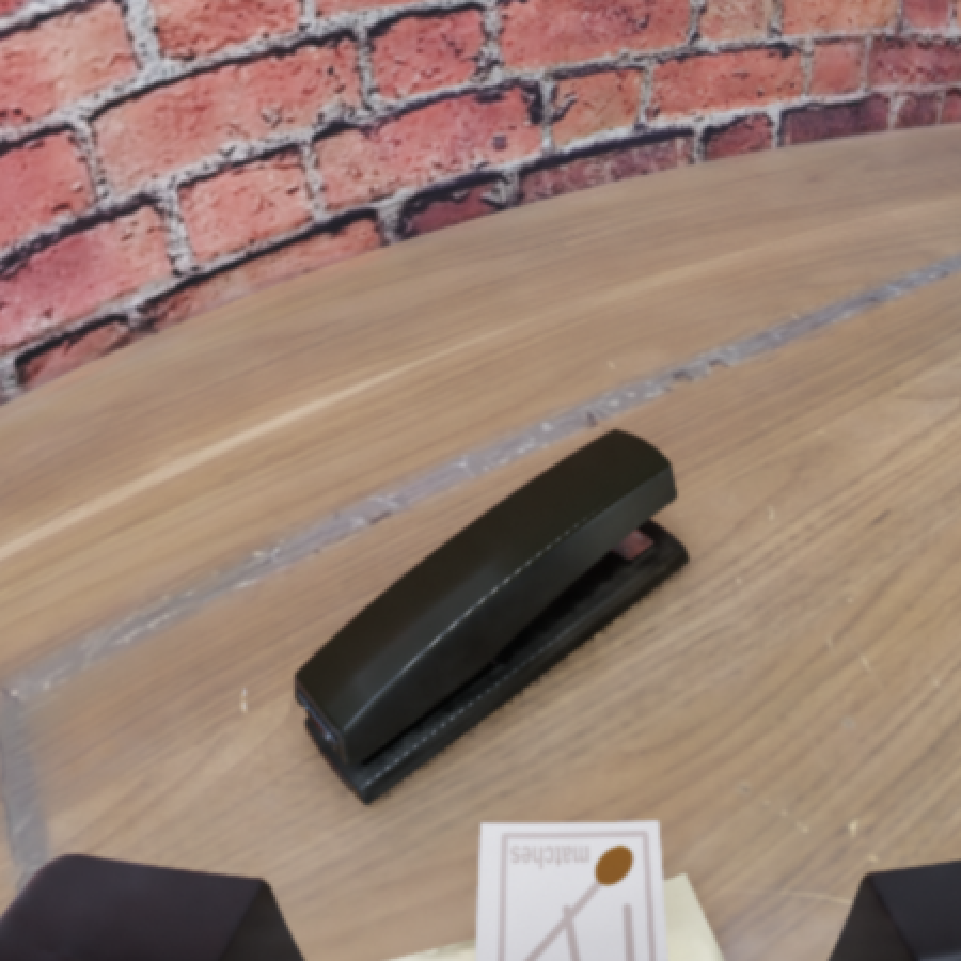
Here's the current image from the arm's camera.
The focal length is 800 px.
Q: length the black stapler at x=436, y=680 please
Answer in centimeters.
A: About 14.9cm.
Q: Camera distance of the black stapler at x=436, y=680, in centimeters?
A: About 23.9cm.
